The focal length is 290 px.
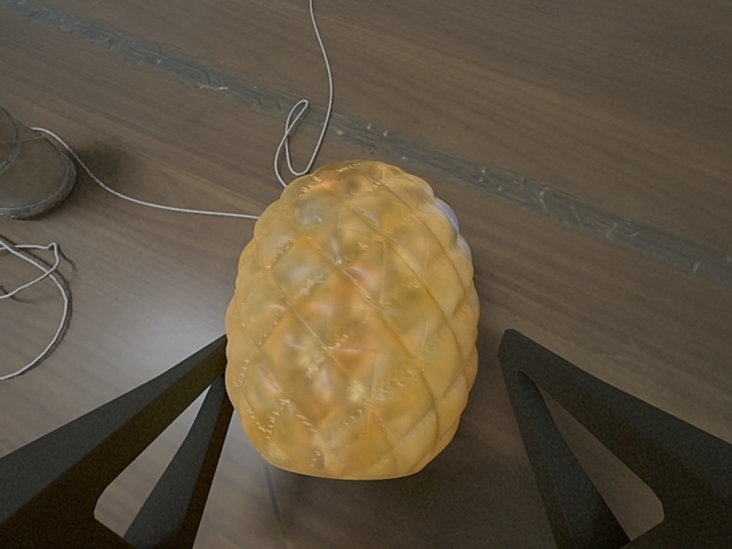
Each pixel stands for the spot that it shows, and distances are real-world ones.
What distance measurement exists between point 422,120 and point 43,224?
0.796 feet

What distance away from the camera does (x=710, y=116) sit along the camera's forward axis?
191mm

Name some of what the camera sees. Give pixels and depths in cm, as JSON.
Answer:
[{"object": "loose white string", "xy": [41, 278], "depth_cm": 14.8}]

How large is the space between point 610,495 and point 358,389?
0.460 feet

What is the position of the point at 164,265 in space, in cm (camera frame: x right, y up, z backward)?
(-11.3, 0.5, -16.0)

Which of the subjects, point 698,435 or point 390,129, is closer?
point 698,435

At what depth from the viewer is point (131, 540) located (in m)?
0.076

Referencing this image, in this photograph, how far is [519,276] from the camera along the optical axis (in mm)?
156

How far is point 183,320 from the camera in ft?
0.492

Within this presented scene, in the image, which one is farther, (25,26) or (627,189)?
(25,26)

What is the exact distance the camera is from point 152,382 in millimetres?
73

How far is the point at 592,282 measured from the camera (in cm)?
15.4

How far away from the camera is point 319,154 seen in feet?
0.605

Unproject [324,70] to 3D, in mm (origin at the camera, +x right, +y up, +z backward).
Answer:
(-30, 149, -210)

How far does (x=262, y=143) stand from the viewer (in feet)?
0.617

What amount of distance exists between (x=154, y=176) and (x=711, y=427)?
32.4 centimetres

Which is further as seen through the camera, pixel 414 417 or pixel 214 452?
pixel 214 452

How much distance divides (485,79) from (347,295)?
0.219 m
